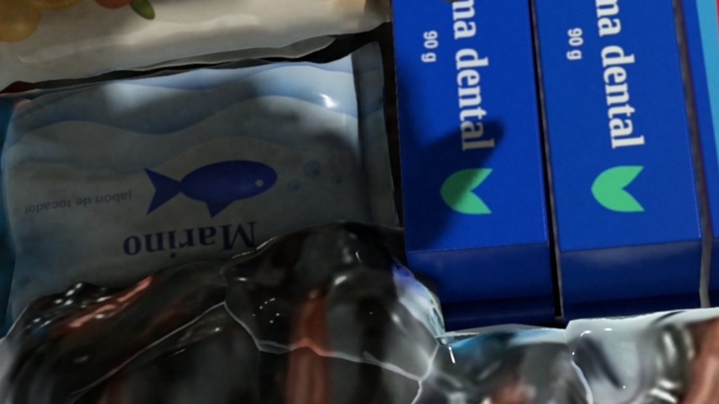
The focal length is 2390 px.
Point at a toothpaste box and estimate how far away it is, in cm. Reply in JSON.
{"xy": [639, 214], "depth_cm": 58.1}
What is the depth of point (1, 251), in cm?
62.9
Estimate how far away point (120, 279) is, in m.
0.613
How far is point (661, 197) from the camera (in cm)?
58.2
